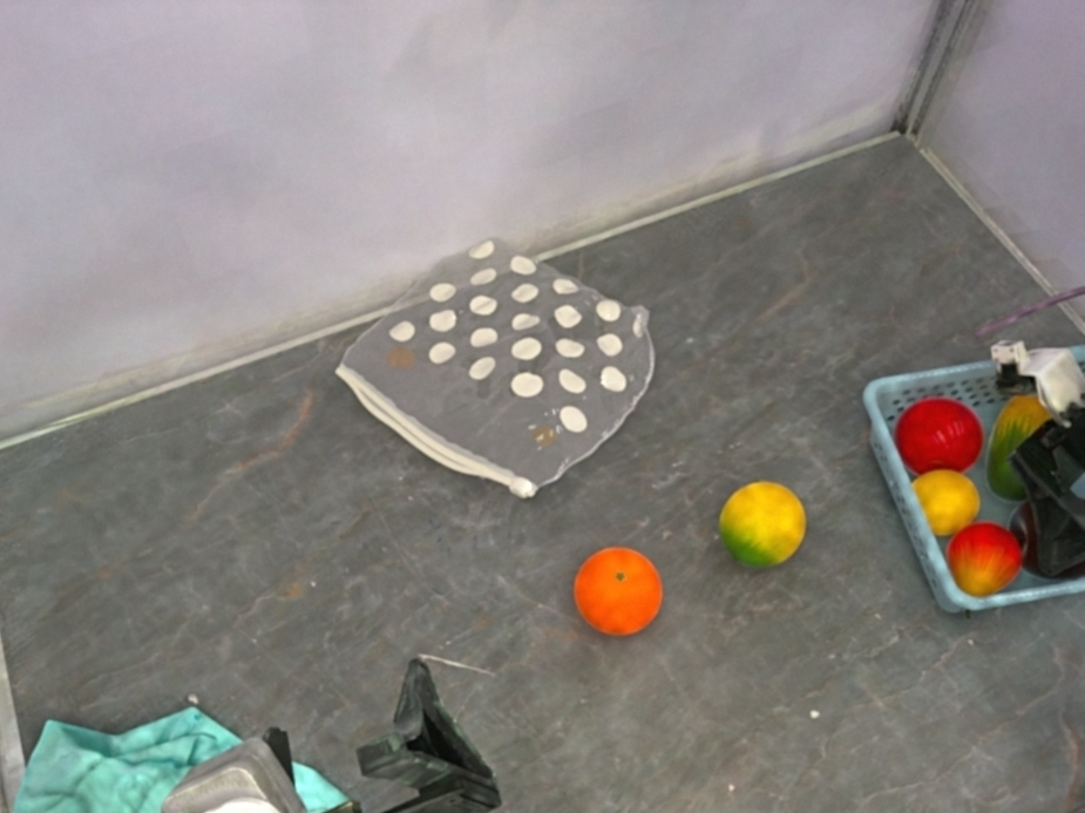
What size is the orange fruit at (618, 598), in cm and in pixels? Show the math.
Physical span ≈ 7.5 cm
Edge pixels: (618, 548), (618, 634)
Span in pixels = 634 - 548 = 86 px
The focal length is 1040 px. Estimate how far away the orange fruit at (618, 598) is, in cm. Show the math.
Distance from the camera = focal length × physical span / span in pixels = 1040 × 7.5 / 86 = 90.7 cm
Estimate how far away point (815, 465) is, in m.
1.02
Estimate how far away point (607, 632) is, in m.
0.91
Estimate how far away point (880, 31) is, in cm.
114.6
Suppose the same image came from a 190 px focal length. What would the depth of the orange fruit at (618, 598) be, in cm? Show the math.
Distance from the camera = focal length × physical span / span in pixels = 190 × 7.5 / 86 = 16.6 cm
